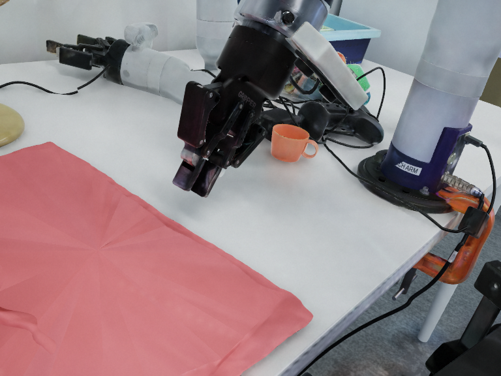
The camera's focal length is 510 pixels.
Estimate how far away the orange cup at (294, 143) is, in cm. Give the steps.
True size ≈ 7.0 cm
Endpoints: (271, 142), (317, 144)
Size in pixels = √((317 − 271)² + (144 − 142)²) = 46 px
Depth = focal length × true size ÷ size in pixels = 510 × 7.0 ÷ 46 = 77.6 cm
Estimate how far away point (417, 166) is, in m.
0.718
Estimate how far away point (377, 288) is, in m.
0.546
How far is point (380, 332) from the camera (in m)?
1.587
